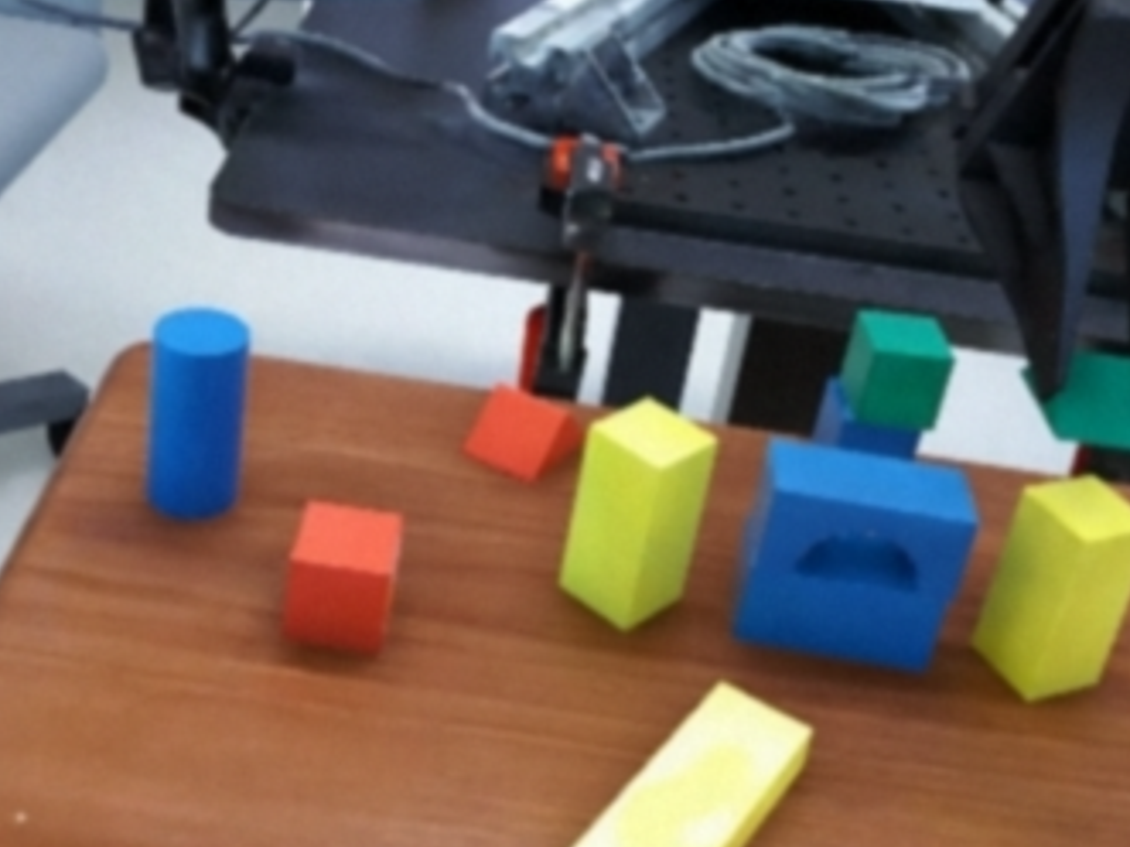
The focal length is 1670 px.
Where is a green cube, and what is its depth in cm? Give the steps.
Position in the image: (882, 356)
Edges: (890, 426), (904, 314)
Apparent size = √((904 - 890)² + (426 - 314)²) = 113 px
Real size ≈ 4.0 cm
Distance = focal length · real size / apparent size = 1670 · 4.0 / 113 = 59.1 cm
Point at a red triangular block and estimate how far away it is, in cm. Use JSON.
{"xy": [534, 435], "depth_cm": 57.9}
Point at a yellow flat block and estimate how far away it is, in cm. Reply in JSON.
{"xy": [677, 841], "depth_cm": 41.5}
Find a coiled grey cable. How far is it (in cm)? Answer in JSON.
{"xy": [879, 59], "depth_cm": 91.6}
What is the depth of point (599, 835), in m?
0.41
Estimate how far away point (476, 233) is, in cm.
70.9
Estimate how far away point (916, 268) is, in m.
0.74
